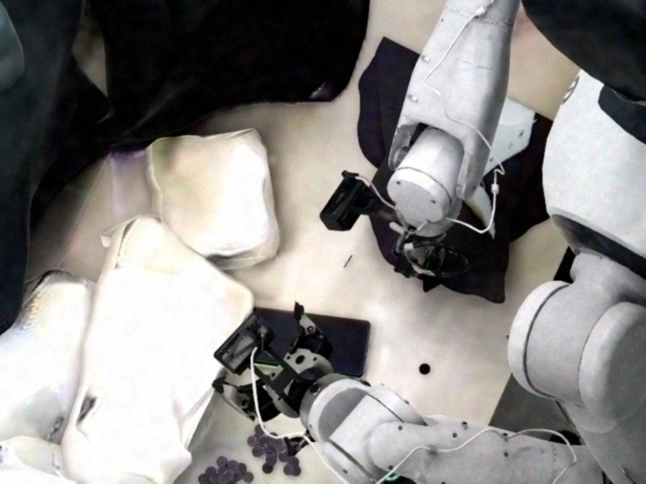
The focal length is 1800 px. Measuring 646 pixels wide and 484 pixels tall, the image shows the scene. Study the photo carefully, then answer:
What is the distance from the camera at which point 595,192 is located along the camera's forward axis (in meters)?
1.75

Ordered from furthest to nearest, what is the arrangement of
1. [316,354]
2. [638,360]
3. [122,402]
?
[122,402] → [316,354] → [638,360]

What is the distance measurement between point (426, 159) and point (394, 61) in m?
0.41

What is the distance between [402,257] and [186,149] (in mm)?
356

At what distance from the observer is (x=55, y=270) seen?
2.36 meters

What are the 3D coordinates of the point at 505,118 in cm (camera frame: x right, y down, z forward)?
(24.5, -16.6, 242.2)

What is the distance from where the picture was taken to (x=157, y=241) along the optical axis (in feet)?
7.73

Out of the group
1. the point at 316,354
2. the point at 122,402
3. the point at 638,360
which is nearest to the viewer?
the point at 638,360

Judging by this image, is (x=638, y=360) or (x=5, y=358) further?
(x=5, y=358)

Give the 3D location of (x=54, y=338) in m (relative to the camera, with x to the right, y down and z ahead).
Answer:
(-0.350, 0.125, 2.341)

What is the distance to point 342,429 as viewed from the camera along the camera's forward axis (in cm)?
191.9

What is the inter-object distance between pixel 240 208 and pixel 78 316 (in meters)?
0.25

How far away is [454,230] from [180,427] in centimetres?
44.1

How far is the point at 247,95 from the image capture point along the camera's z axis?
2.44 metres

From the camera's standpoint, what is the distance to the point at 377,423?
1904 millimetres

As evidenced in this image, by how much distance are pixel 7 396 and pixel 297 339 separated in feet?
1.52

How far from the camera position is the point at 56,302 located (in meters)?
2.35

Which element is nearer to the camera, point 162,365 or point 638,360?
point 638,360

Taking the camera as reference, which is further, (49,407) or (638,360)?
(49,407)

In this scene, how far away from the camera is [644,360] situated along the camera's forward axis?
69.08 inches

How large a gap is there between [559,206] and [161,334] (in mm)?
702

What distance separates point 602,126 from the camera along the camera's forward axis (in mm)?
1767

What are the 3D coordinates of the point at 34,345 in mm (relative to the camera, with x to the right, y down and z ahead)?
(-375, 135, 2337)
